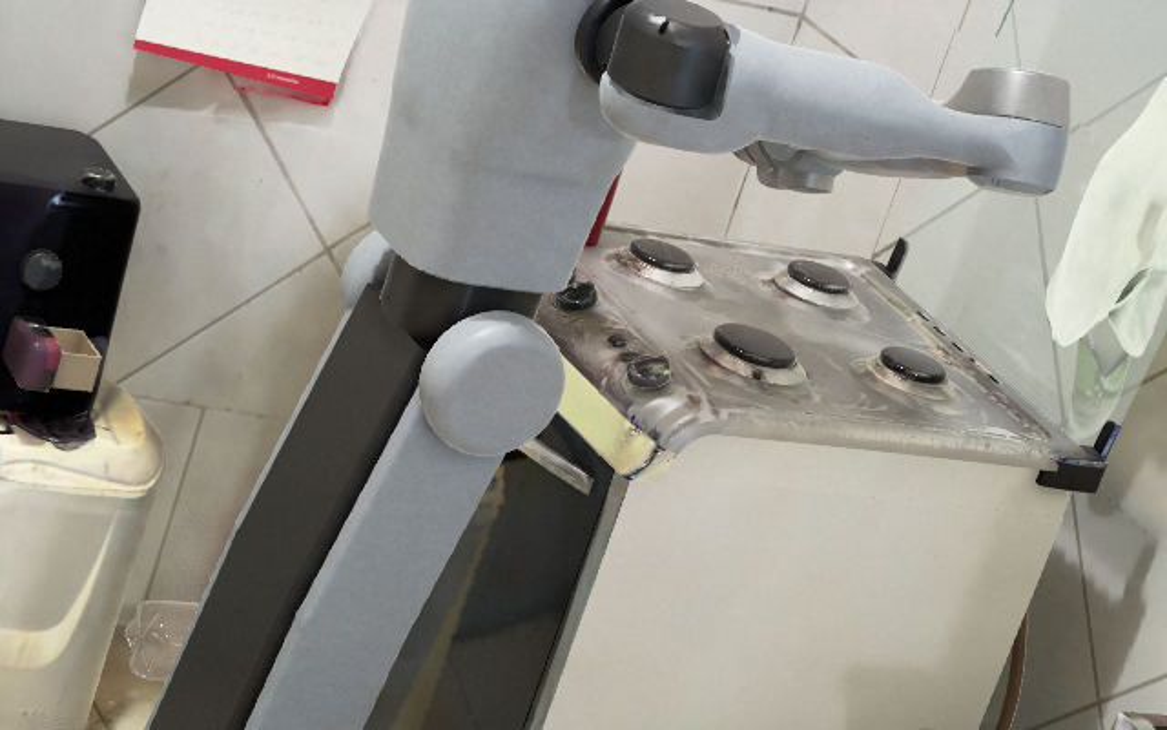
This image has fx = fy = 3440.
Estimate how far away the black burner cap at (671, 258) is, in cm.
385.7
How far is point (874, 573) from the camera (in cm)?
369.1
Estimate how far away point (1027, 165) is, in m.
3.15
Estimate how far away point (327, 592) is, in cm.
334.0
